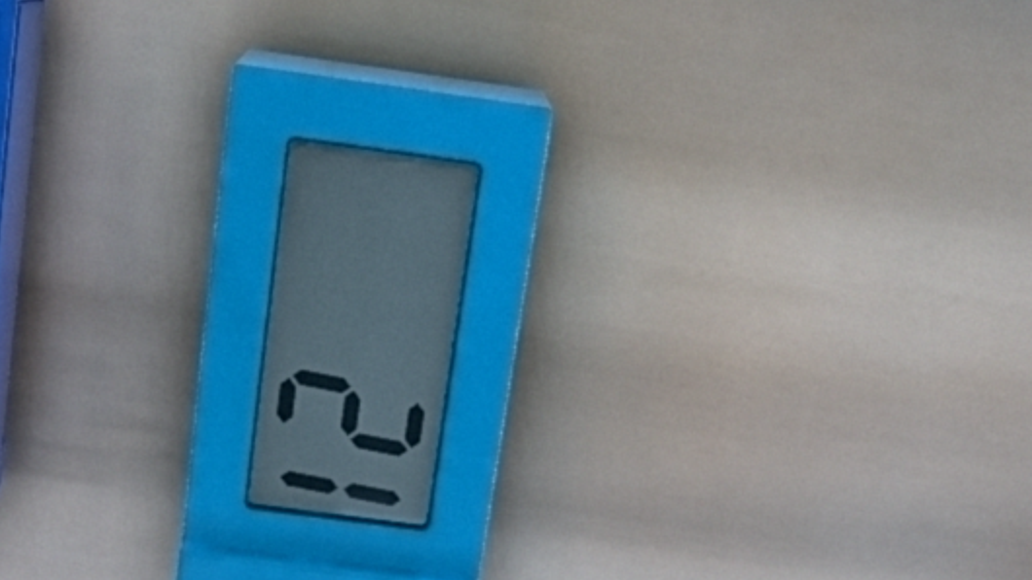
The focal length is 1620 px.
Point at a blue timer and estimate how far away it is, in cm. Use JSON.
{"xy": [390, 277], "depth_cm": 17.6}
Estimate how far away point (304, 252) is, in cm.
17.5
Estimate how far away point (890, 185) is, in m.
0.188
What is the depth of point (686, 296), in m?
0.191
